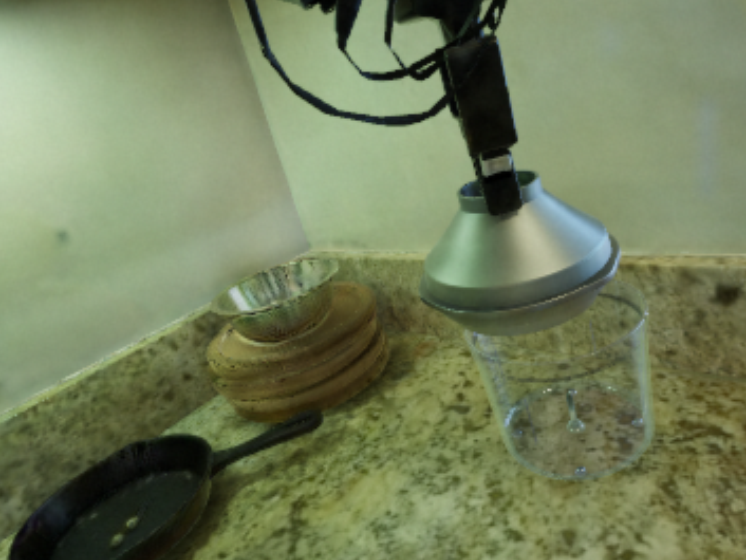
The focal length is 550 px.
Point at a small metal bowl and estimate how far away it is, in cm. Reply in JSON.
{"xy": [267, 315], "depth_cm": 53.2}
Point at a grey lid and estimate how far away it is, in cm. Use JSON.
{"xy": [575, 260], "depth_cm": 32.5}
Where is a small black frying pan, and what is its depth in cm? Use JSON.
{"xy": [168, 491], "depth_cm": 49.8}
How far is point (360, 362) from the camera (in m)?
0.573
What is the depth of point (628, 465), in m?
0.395
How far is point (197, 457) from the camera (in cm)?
51.4
